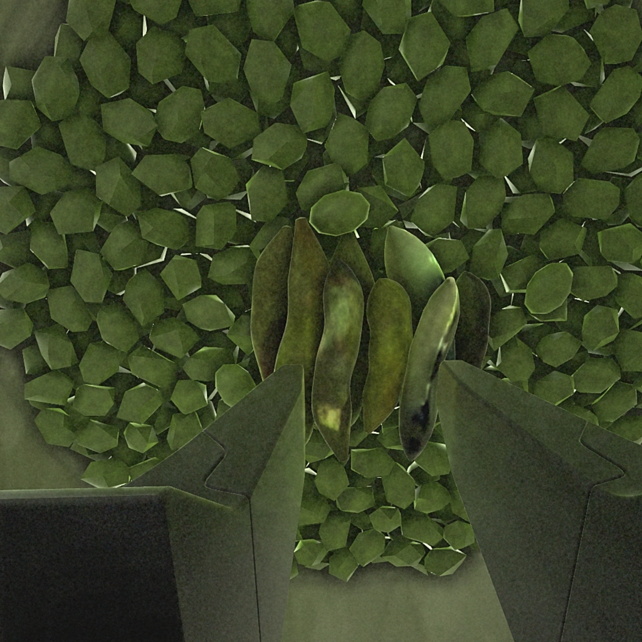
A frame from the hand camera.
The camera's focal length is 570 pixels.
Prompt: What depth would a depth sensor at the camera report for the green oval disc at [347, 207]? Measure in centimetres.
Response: I'd estimate 12.3 cm.

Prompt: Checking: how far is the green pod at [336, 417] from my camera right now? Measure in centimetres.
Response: Looks like 12.6 cm.

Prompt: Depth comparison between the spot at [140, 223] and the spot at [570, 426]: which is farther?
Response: The spot at [140, 223] is the farther one.

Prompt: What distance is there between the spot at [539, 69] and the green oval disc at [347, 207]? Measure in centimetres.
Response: About 5.0 cm, straight-line.

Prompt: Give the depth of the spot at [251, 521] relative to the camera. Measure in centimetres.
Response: That's 6.1 cm.

